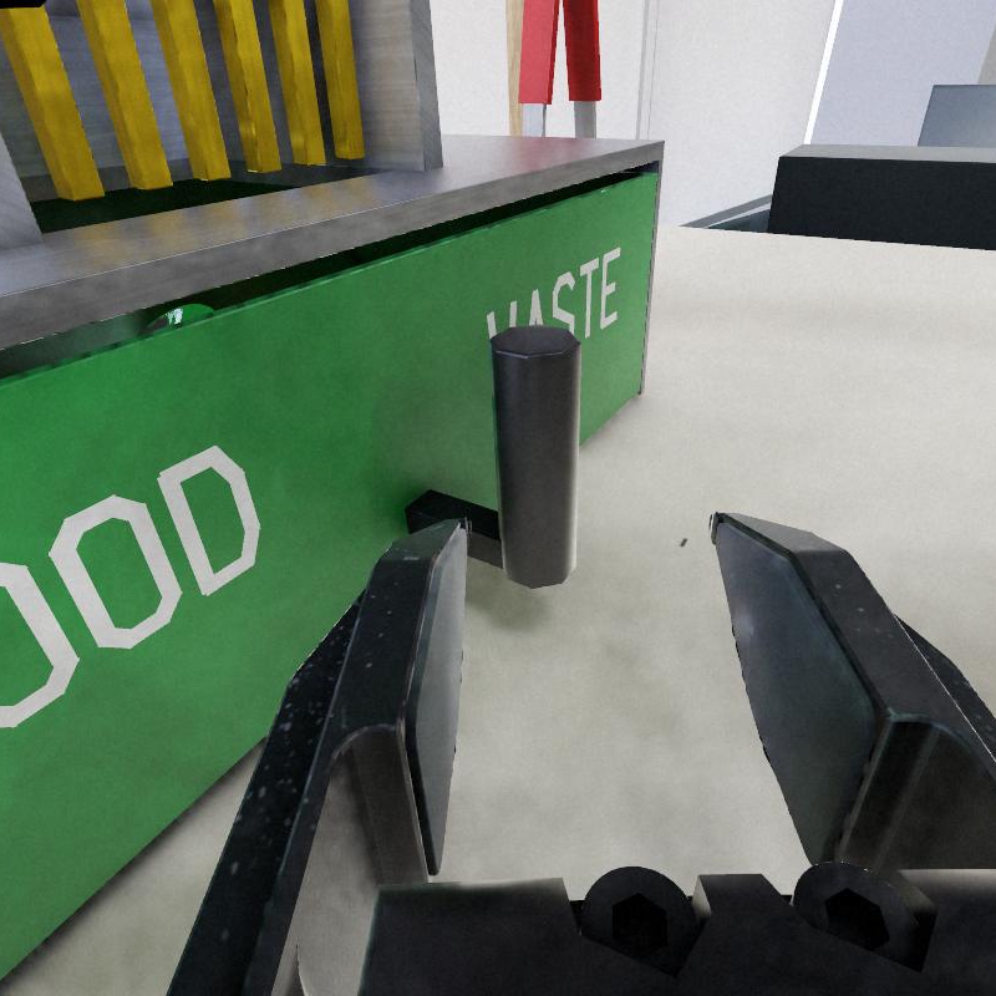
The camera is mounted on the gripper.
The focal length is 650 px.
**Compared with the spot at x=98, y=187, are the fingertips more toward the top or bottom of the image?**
The fingertips are closer to the bottom edge than the spot at x=98, y=187.

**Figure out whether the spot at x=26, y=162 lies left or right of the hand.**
Easy: left.

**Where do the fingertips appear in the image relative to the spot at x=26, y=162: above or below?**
The fingertips appear below the spot at x=26, y=162 in the image.

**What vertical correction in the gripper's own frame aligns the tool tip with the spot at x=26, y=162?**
The gripper's vertical error to the spot at x=26, y=162, expressed in its own frame, is 1.9 inches up.

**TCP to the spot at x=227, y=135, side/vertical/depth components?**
The fingertips need to go 4.0 inches to the left, 2.1 inches up and 5.3 inches forward.

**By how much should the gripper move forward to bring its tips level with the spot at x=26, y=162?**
The spot at x=26, y=162 is 4.0 inches ahead.

